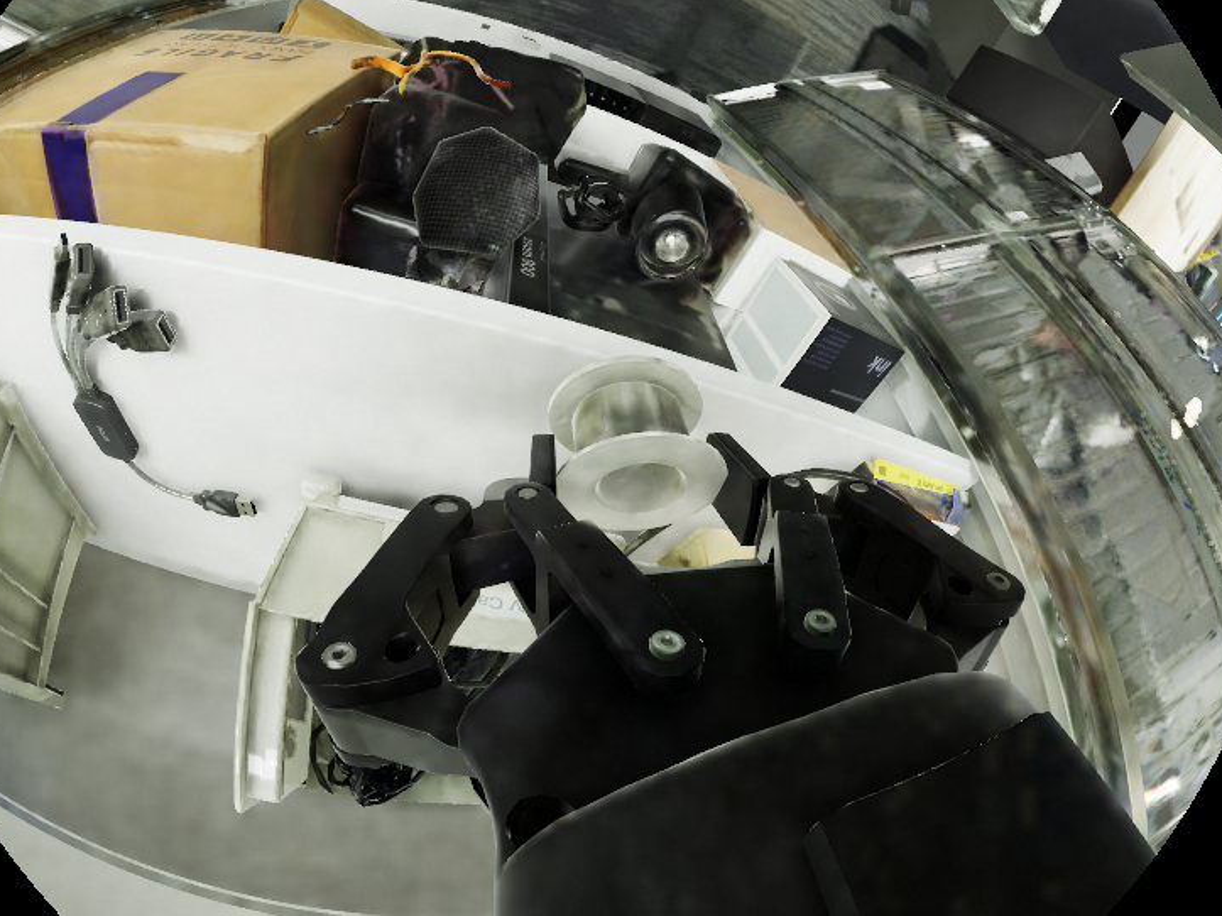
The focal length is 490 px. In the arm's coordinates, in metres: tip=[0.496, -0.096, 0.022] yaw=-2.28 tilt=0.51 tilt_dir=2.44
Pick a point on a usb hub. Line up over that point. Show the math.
Usb hub: pixel (107, 428)
Spot straight below the gripper: (615, 360)
Error right in the image ≈ -0.274 m
Error up in the image ≈ -0.022 m
Image right, in the arm's axes = (cos(yaw), sin(yaw)) = (cos(-2.28), sin(-2.28)) = (-0.651, -0.759)
Image up, in the arm's axes = (-sin(yaw), cos(yaw)) = (0.759, -0.651)
Move = error right · image right + error up · image up = -0.274 · (-0.651, -0.759) + (-0.022) · (0.759, -0.651) = (0.162, 0.222) m
Target = tip + move = (0.496, -0.096) + (0.162, 0.222) = (0.658, 0.126) m
Length of the move = √(0.162² + 0.222²) = 0.275 m
Lined up before moving (within 0.02 m)? 0.275 ≥ 0.02, so no
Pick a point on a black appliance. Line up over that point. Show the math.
Black appliance: pixel (697, 218)
Spot straight below the gripper: (615, 360)
Error right in the image ≈ 0.108 m
Error up in the image ≈ -0.055 m, after correcting for the viewing angle (in raw pixels, the point is above the landing spot)
Image right, in the arm's axes = (cos(yaw), sin(yaw)) = (cos(-2.28), sin(-2.28)) = (-0.651, -0.759)
Image up, in the arm's axes = (-sin(yaw), cos(yaw)) = (0.759, -0.651)
Move = error right · image right + error up · image up = 0.108 · (-0.651, -0.759) + (-0.055) · (0.759, -0.651) = (-0.112, -0.046) m
Target = tip + move = (0.496, -0.096) + (-0.112, -0.046) = (0.384, -0.142) m
Length of the move = √((-0.112)² + (-0.046)²) = 0.121 m
Lined up before moving (within 0.02 m)? 0.121 ≥ 0.02, so no
